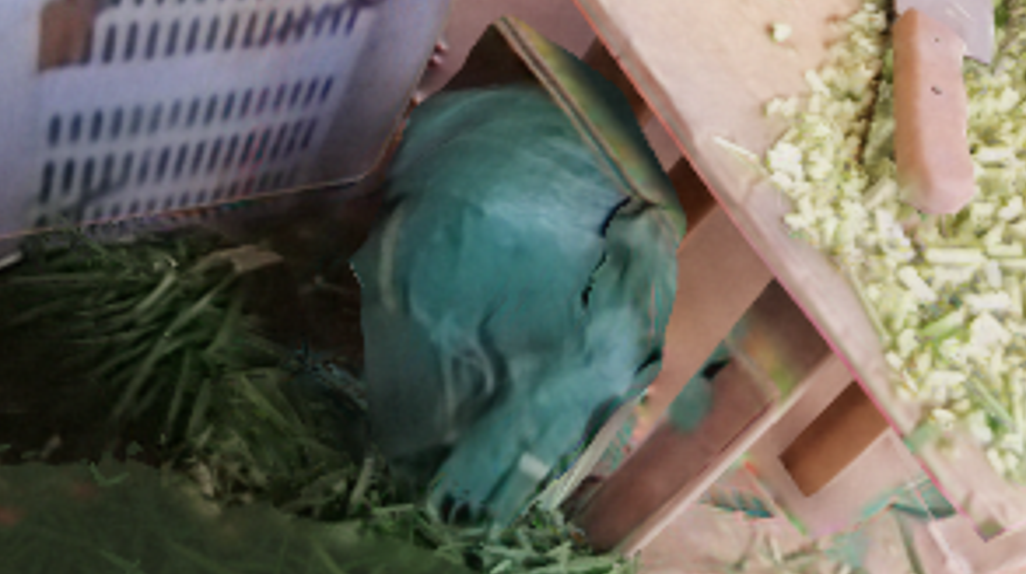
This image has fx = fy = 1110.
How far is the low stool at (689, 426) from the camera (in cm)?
63.4
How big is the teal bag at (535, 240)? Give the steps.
True size ≈ 26.5 cm
Opposite edges: (423, 503), (605, 78)
Size in pixels = √((605 - 423)² + (503 - 78)²) = 462 px
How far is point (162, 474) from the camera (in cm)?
64.6
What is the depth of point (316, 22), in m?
0.638
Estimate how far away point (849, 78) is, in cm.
48.7
